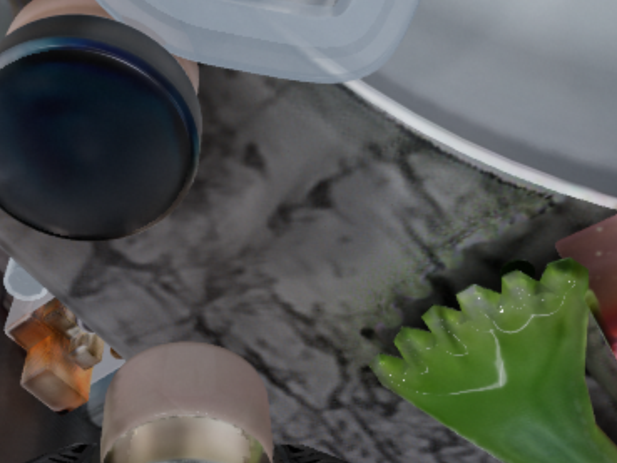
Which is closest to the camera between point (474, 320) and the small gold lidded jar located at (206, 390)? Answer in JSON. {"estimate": "small gold lidded jar located at (206, 390)"}
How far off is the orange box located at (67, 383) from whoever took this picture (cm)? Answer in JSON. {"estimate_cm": 63.2}
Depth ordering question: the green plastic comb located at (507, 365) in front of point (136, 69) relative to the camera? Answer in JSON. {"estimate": false}
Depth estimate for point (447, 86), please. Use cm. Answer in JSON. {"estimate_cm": 24.3}
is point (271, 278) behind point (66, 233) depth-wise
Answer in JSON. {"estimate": true}
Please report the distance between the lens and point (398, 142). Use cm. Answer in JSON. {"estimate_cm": 21.1}
